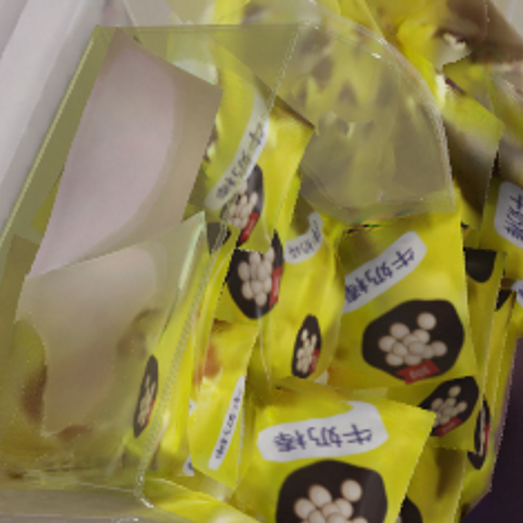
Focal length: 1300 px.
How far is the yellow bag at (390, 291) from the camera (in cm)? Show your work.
Real span: about 6.3 cm
Opposite edges: (345, 296), (464, 284)
Span in pixels = sqrt((464 - 345)^2 + (296 - 284)^2) = 120 px
Distance from the camera = focal length * real span / span in pixels = 1300 * 6.3 / 120 = 68.2 cm
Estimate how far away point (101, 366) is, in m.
0.485
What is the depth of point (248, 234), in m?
0.580
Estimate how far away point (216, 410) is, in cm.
56.0
